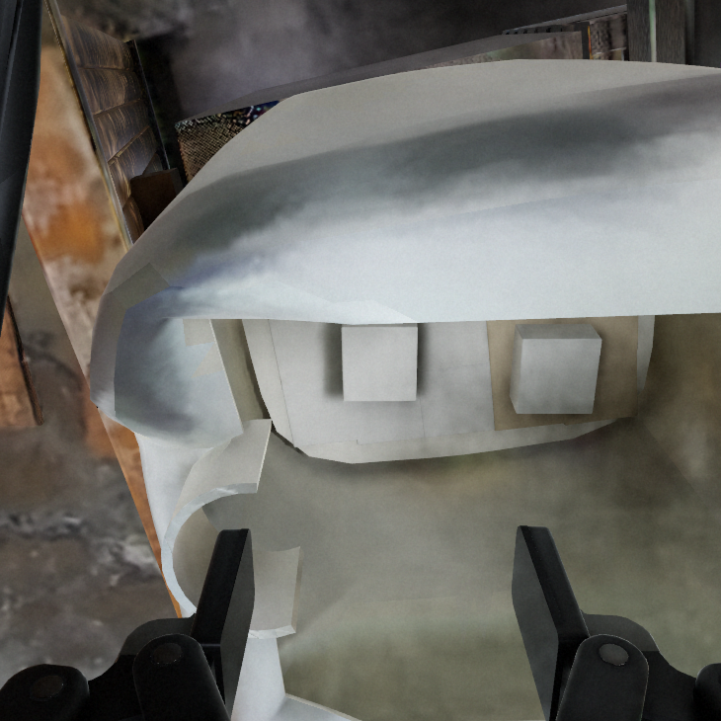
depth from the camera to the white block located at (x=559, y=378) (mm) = 431
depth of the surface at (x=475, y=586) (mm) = 387
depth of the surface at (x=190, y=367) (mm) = 218
